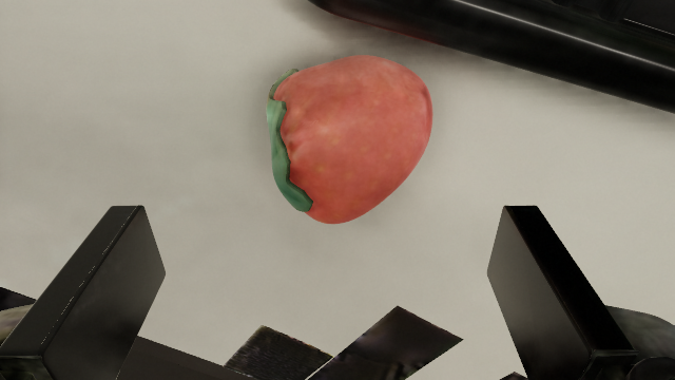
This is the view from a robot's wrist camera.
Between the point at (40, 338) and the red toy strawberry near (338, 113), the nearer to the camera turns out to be the point at (40, 338).
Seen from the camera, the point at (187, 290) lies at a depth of 22 centimeters.
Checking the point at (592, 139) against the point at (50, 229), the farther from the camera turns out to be the point at (50, 229).
